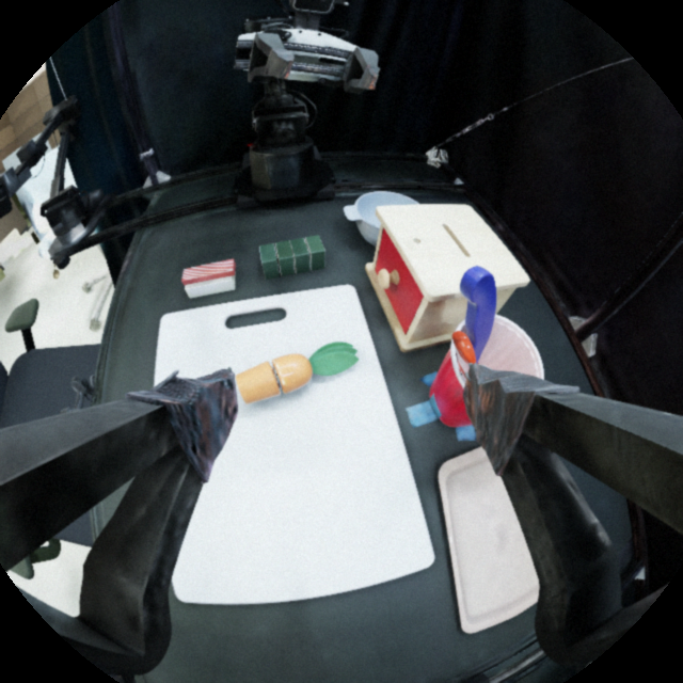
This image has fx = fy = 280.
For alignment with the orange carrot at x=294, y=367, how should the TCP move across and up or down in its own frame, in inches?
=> 2.0 inches to the left, 4.2 inches down
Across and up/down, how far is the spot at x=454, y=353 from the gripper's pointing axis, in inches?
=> 3.5 inches to the right, 2.5 inches down
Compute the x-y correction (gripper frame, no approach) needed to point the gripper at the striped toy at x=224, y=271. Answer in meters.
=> 0.159 meters to the left, 0.034 meters down
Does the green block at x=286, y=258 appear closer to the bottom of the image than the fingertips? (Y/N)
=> N
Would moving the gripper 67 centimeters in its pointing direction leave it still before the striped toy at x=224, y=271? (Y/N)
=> N
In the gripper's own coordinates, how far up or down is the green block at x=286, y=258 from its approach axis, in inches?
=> 1.0 inches down
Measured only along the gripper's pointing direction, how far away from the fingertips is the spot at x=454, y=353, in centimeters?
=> 12.2 centimeters
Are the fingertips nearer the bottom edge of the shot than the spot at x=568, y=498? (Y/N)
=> N
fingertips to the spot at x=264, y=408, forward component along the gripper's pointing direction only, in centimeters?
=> 15.9 centimeters
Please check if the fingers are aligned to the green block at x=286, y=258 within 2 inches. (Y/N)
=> N
